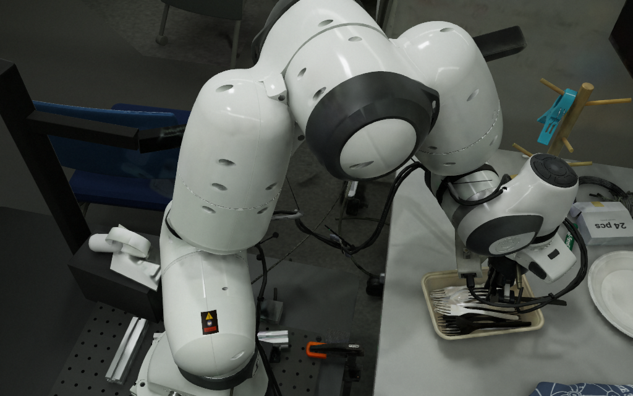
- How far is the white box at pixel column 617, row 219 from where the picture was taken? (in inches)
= 49
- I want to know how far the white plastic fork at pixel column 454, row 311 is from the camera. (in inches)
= 43
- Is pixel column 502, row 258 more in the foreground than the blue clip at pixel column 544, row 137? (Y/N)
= Y.
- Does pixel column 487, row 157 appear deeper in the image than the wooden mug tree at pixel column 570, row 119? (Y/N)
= N.
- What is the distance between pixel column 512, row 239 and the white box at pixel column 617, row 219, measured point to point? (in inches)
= 26
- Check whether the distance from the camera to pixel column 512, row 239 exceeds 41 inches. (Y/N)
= N.
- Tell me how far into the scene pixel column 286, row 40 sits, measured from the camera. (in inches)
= 19
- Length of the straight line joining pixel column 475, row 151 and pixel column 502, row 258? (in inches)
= 15
